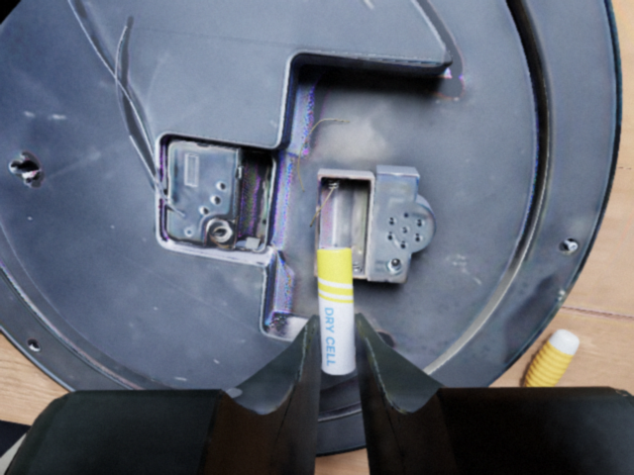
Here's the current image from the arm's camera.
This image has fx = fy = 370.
Can you tell how far the surface at x=583, y=130 is from the camera?
A. 60 millimeters
B. 103 millimeters
C. 35 millimeters
D. 177 millimeters
D. 177 millimeters
Straight-line distance, the yellow screwdriver near x=541, y=372 to the grey perforated block near x=378, y=231?
A. 42 millimeters
B. 81 millimeters
C. 159 millimeters
D. 311 millimeters
C. 159 millimeters
Is the yellow screwdriver near x=541, y=372 farther from the camera than the grey perforated block near x=378, y=231?
A. Yes
B. No
A. Yes
camera to the surface at x=430, y=235 distance pls
A. 186 millimeters
B. 93 millimeters
A. 186 millimeters
What's the depth to the surface at x=428, y=328?
A. 92 millimeters
B. 142 millimeters
C. 221 millimeters
C. 221 millimeters
